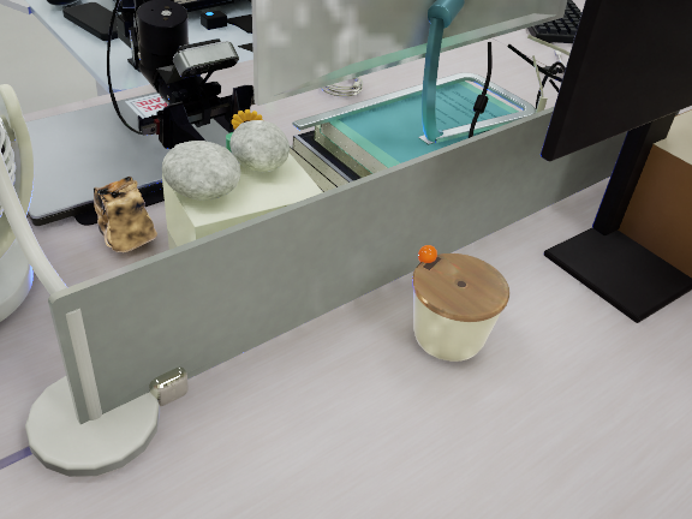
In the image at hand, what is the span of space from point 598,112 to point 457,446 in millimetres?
344

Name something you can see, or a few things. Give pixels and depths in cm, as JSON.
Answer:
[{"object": "wooden lid", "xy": [451, 275], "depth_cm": 77.3}, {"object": "ornament", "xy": [266, 145], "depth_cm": 78.7}, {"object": "monitor", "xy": [333, 39], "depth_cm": 81.3}, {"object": "cream pot", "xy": [473, 338], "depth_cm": 75.7}, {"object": "black book", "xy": [323, 156], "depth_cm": 99.9}, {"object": "black slab", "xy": [101, 19], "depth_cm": 149.6}]

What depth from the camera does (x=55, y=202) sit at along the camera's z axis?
36.09 inches

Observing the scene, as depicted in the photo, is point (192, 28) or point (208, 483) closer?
point (208, 483)

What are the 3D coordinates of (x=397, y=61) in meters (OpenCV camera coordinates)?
(0.065, -0.251, 0.925)

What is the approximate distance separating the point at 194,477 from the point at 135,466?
0.180ft

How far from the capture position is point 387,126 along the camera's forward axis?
980 mm

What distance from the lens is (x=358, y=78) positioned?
49.79 inches

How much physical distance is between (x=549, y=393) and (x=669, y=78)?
1.119 feet

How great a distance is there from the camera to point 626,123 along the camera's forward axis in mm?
723

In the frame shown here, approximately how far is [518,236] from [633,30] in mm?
381

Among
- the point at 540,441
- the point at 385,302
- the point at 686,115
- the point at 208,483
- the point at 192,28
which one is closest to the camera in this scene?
the point at 208,483

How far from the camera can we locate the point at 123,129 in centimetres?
106.4

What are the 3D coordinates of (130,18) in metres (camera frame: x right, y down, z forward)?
(-0.383, -0.428, 1.295)

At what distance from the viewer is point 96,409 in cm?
66.6

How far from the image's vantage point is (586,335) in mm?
839

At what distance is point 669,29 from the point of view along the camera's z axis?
2.202 feet

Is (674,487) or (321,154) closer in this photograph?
(674,487)
